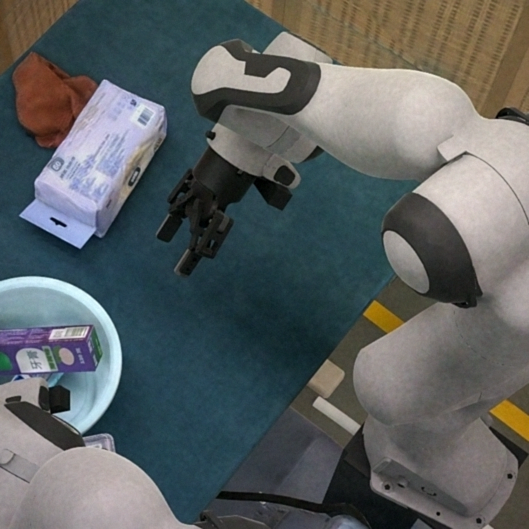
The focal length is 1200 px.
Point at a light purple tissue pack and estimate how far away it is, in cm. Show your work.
Position in the image: (91, 148)
Edge pixels: (53, 234), (139, 97)
Span in pixels = √((139 - 53)² + (234 - 97)²) = 162 px
Real span ≈ 25.1 cm
Distance from the camera = focal length · real span / span in pixels = 1200 · 25.1 / 162 = 185.9 cm
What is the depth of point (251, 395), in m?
1.720
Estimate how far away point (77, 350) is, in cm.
161.6
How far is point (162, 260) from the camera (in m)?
1.803
